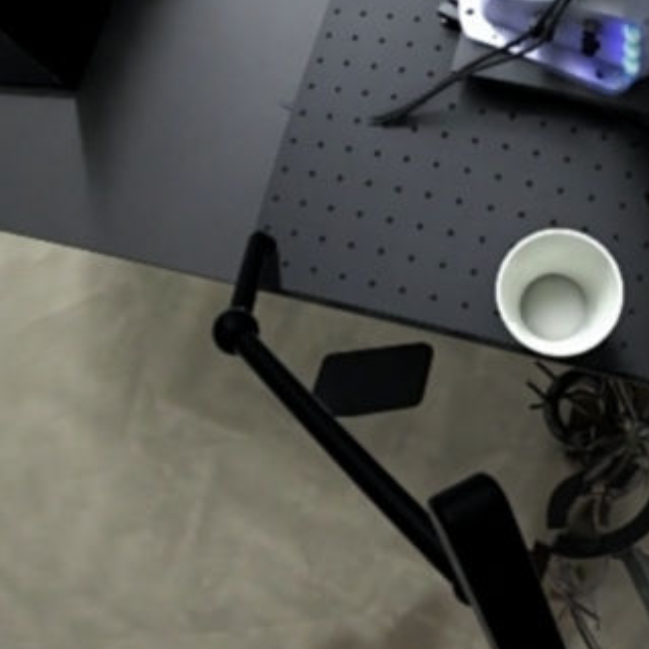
Distance (the paper cup seen at column 576, row 314, the spot at column 232, row 271)	13.0 inches.
3D dist the spot at column 200, row 11 to the spot at column 247, row 100	5.9 inches.
greater camera distance (the spot at column 200, row 11, the paper cup seen at column 576, row 314)	The spot at column 200, row 11.
the spot at column 562, row 277–the spot at column 503, row 249 distance	2.3 inches.
real distance the spot at column 434, row 55 to the spot at column 485, row 222	7.0 inches.
